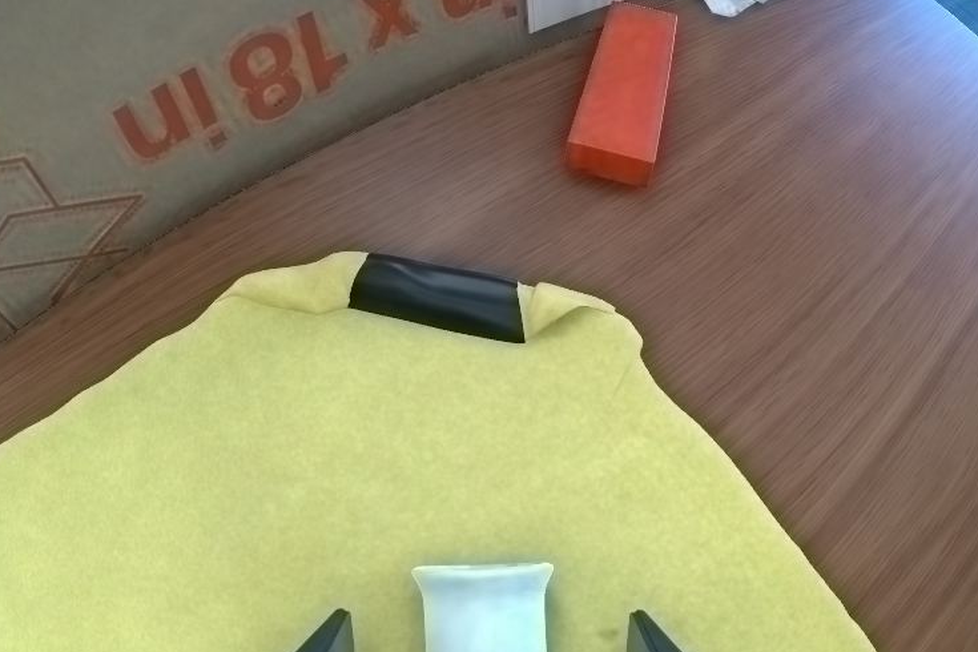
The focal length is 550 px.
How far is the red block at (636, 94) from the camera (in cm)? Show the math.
Physical span ≈ 2.8 cm
Opposite edges: (586, 82), (665, 102)
Apparent span = √((665 - 586)² + (102 - 82)²) = 81 px
Distance = focal length × physical span / apparent span = 550 × 2.8 / 81 = 19.0 cm
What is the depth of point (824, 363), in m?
0.14
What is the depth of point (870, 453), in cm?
12.6
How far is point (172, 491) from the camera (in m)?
0.12
